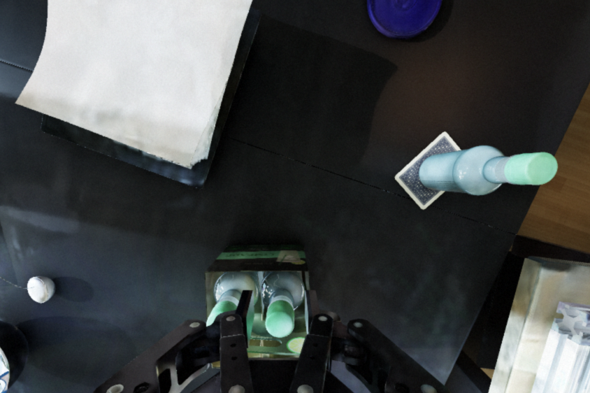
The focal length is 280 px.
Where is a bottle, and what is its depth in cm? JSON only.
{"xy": [472, 174], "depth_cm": 27.4}
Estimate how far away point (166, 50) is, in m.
0.276
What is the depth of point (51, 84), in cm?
28.4
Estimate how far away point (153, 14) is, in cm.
26.9
